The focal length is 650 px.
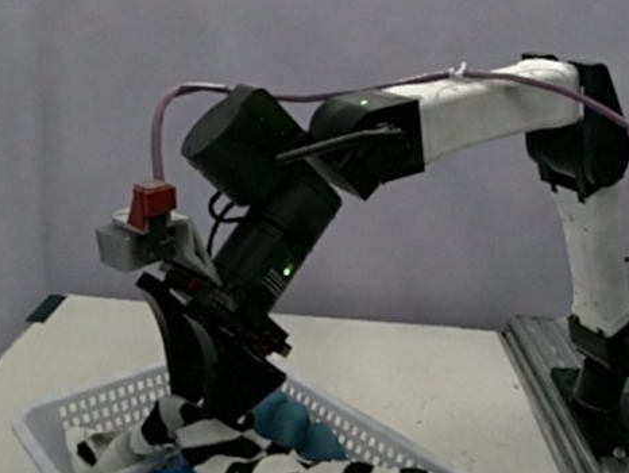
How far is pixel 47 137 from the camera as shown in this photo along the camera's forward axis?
0.991 metres

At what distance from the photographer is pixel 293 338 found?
0.922 metres

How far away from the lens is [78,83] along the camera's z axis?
96.5cm

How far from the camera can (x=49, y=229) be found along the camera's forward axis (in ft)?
3.404

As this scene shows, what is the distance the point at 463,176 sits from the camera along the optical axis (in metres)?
0.992

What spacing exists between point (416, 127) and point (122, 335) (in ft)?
1.918

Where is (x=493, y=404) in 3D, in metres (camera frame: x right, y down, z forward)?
(0.228, 0.212, 0.780)

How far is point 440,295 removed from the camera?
1051 mm

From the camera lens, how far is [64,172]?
1.008 meters

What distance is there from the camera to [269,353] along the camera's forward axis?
48.1 centimetres

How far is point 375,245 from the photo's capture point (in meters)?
1.030

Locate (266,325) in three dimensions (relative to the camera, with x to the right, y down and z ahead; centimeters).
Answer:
(-3.3, 6.1, 44.3)

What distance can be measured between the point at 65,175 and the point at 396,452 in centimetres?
74.1

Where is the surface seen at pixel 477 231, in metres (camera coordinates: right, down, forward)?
(0.261, -0.009, 1.018)

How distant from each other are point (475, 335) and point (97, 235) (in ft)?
2.330
